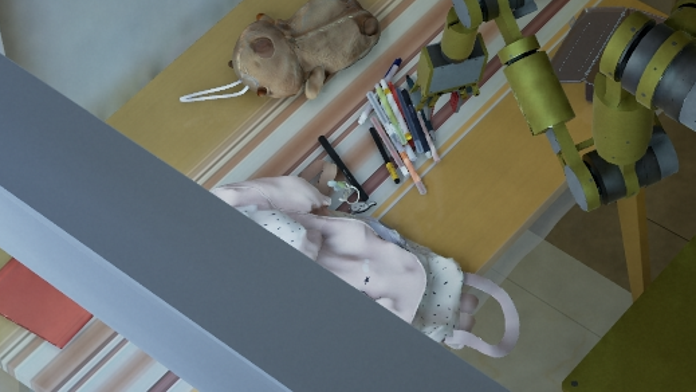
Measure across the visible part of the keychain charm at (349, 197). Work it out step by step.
Actual size ~ 7.7 cm
Endpoints: (328, 181), (367, 210)
Size in pixels = sqrt((367 - 328)**2 + (210 - 181)**2) = 49 px
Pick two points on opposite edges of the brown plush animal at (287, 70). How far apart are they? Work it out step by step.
Actual size ~ 16.0 cm
Endpoints: (249, 24), (311, 99)
Size in pixels = sqrt((311 - 249)**2 + (99 - 24)**2) = 97 px
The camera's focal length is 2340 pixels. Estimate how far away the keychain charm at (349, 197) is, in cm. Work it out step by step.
Depth = focal length * actual size / size in pixels = 2340 * 7.7 / 49 = 367.7 cm
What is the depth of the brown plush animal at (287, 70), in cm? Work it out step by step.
Depth = focal length * actual size / size in pixels = 2340 * 16.0 / 97 = 386.0 cm
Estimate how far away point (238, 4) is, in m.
3.938
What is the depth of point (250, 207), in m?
3.505
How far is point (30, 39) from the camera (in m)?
3.677
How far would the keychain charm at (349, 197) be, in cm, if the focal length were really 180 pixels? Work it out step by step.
Depth = focal length * actual size / size in pixels = 180 * 7.7 / 49 = 28.3 cm
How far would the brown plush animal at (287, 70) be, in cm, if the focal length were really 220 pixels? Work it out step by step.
Depth = focal length * actual size / size in pixels = 220 * 16.0 / 97 = 36.3 cm
